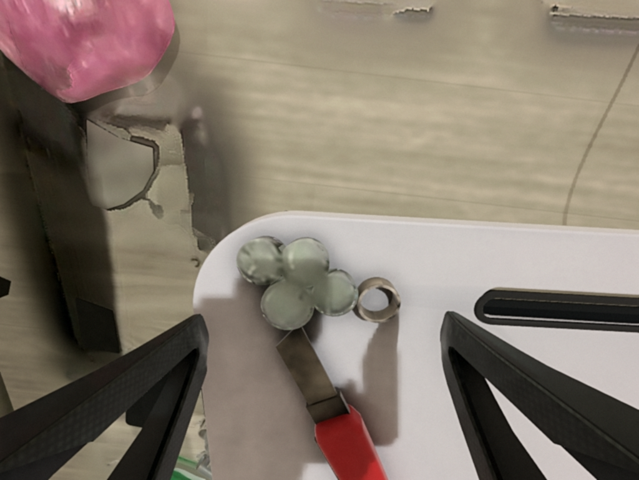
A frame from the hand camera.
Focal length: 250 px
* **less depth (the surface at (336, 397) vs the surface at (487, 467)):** surface at (487, 467)
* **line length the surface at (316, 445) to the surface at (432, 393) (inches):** 3
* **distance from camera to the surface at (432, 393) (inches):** 6
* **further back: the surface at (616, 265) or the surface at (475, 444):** surface at (616, 265)
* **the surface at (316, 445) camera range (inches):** 7
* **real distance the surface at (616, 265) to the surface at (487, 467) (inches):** 5
